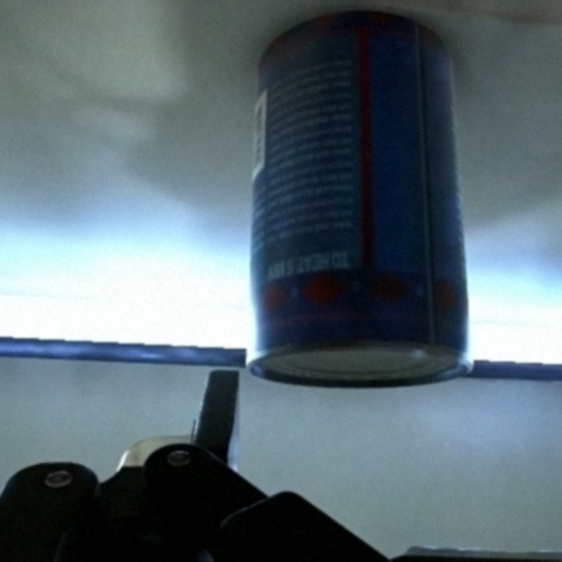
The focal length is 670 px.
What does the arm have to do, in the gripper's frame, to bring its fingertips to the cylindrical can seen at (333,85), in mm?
18 to the left; 73 up; 67 forward

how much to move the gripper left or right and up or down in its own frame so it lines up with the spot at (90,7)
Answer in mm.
98 to the left; 98 up

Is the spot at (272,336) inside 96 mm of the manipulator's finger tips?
Yes.

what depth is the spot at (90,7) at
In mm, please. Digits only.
223

